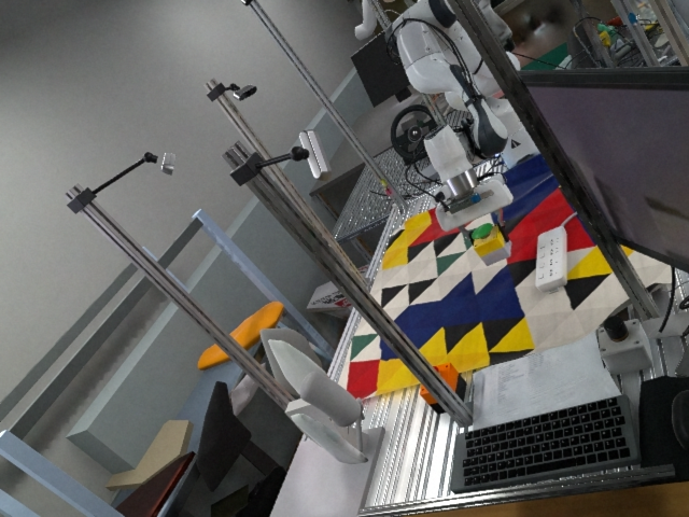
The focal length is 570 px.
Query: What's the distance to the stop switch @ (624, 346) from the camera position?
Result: 102 centimetres.
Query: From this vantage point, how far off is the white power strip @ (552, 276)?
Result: 135 centimetres.
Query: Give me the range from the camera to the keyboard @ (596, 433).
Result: 97 centimetres.
